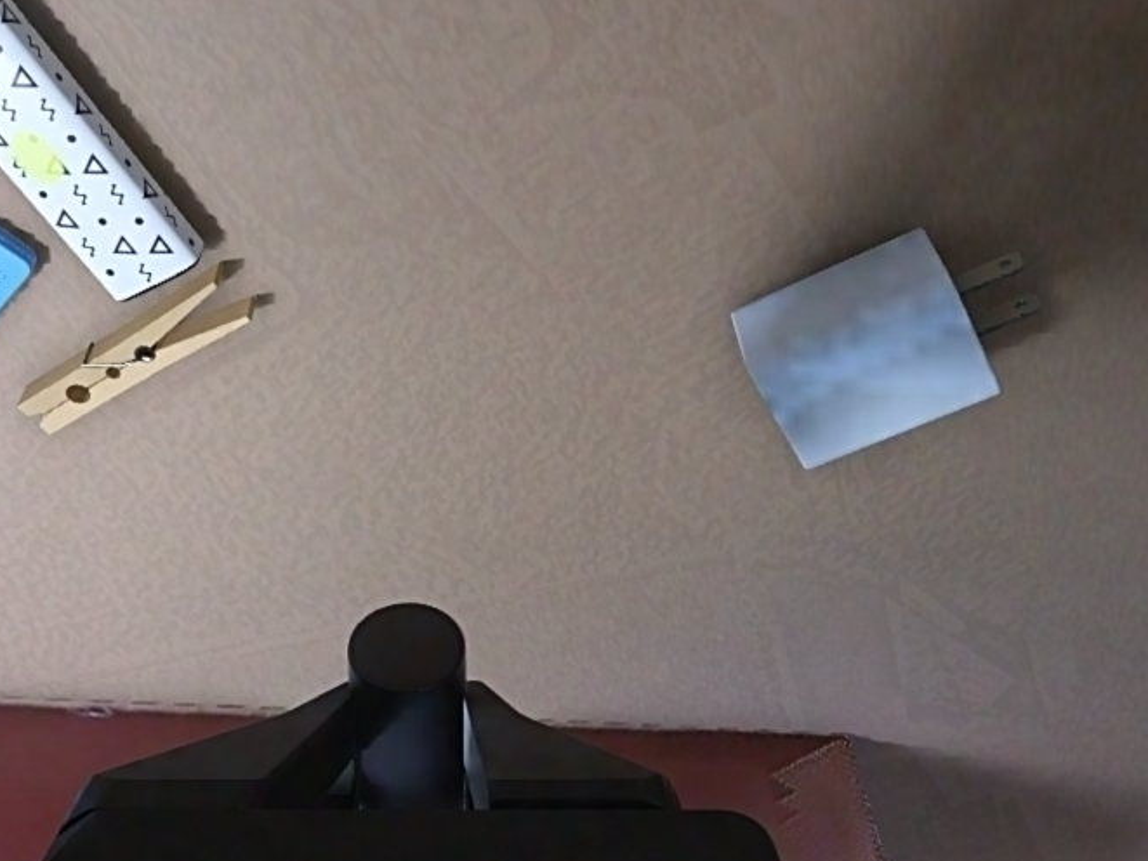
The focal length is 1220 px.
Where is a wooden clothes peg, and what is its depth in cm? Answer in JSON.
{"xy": [75, 381], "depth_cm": 29.1}
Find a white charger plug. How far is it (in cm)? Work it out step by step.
Pixel: (891, 339)
Opposite edges: (860, 253), (927, 421)
Size in the image = √((927 − 860)² + (421 − 253)²) = 181 px
Physical size ≈ 4.1 cm
Depth = focal length × physical size / size in the image = 1220 × 4.1 / 181 = 27.6 cm
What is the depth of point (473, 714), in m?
0.164
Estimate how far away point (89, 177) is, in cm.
25.8
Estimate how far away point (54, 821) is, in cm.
33.9
